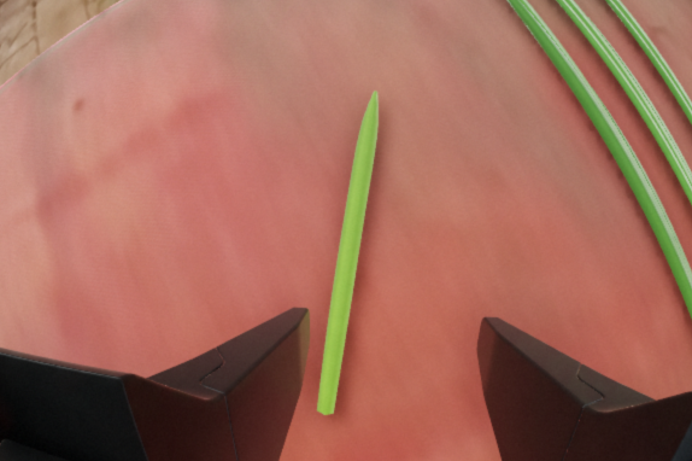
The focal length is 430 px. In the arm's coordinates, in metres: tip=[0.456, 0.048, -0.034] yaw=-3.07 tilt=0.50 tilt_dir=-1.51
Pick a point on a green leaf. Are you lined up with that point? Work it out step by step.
Green leaf: at (345, 266)
Going straight down, the gripper lands at: (390, 331)
Offset right in the image ≈ -0.015 m
Offset up in the image ≈ 0.020 m
Image right, in the arm's axes = (cos(yaw), sin(yaw)) = (cos(-3.07), sin(-3.07)) = (-0.997, -0.072)
Image up, in the arm's axes = (-sin(yaw), cos(yaw)) = (0.072, -0.997)
Move = offset right * image right + offset up * image up = -0.015 * (-0.997, -0.072) + 0.020 * (0.072, -0.997) = (0.016, -0.019) m
New position = tip + move = (0.456, 0.048) + (0.016, -0.019) = (0.472, 0.029) m
Length of the move = sqrt(0.016^2 + (-0.019)^2) = 0.025 m
Lined up (within 0.02 m)? 0.025 >= 0.02, so no
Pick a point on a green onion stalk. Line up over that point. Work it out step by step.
Green onion stalk: at (581, 18)
Going straight down, the gripper lands at: (390, 331)
Offset right in the image ≈ 0.078 m
Offset up in the image ≈ 0.135 m
Image right, in the arm's axes = (cos(yaw), sin(yaw)) = (cos(-3.07), sin(-3.07)) = (-0.997, -0.072)
Image up, in the arm's axes = (-sin(yaw), cos(yaw)) = (0.072, -0.997)
Move = offset right * image right + offset up * image up = 0.078 * (-0.997, -0.072) + 0.135 * (0.072, -0.997) = (-0.068, -0.140) m
New position = tip + move = (0.456, 0.048) + (-0.068, -0.140) = (0.388, -0.092) m
Length of the move = sqrt((-0.068)^2 + (-0.140)^2) = 0.156 m
Lined up before moving (within 0.02 m)? 0.156 >= 0.02, so no
